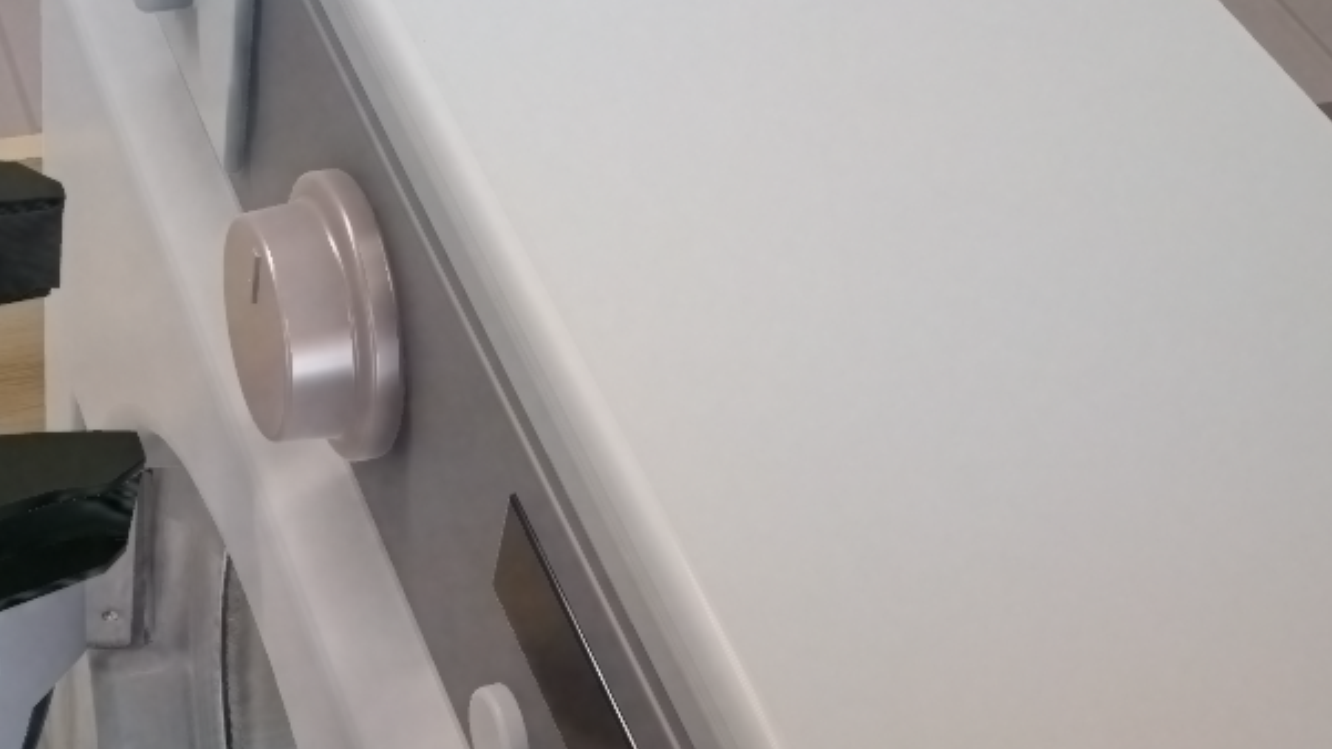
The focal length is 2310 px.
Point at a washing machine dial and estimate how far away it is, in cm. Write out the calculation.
Location: (326, 291)
Opposite edges: (294, 186), (331, 447)
Span in pixels = √((331 - 294)² + (447 - 186)²) = 264 px
True span ≈ 4.5 cm
Depth = focal length · true span / span in pixels = 2310 · 4.5 / 264 = 39.4 cm
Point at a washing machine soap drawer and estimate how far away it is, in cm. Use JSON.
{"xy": [193, 3], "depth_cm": 44.8}
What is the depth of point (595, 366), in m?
0.308
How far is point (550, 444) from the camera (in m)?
0.321
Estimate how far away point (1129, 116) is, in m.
0.358
